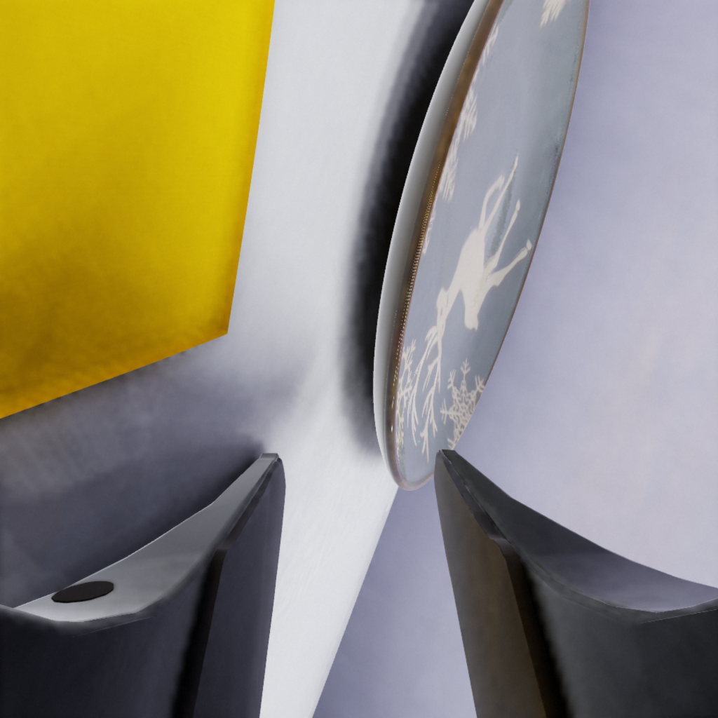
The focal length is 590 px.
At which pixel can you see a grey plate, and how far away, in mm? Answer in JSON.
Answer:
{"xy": [442, 231], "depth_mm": 206}

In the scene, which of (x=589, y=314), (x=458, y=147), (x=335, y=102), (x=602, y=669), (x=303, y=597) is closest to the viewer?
(x=602, y=669)

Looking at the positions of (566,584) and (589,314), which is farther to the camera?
(589,314)

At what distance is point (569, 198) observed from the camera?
0.413 m

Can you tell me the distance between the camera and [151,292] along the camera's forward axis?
0.086 metres

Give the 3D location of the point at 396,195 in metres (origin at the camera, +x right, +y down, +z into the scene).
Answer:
(0.011, -0.048, 0.172)

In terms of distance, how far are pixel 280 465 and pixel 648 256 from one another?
34.1 centimetres

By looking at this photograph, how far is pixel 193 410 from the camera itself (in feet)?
0.369

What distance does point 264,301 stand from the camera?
12.4cm

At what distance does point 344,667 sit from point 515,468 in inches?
6.70

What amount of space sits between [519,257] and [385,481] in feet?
0.493

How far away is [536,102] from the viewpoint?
10.62 inches

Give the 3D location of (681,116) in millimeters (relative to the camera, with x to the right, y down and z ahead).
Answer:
(223, -168, 405)

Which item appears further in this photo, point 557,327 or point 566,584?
point 557,327

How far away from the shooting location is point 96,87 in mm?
67

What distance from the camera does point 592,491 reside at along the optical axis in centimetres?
36.5

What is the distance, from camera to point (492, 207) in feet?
0.877

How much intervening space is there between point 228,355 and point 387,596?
312 millimetres
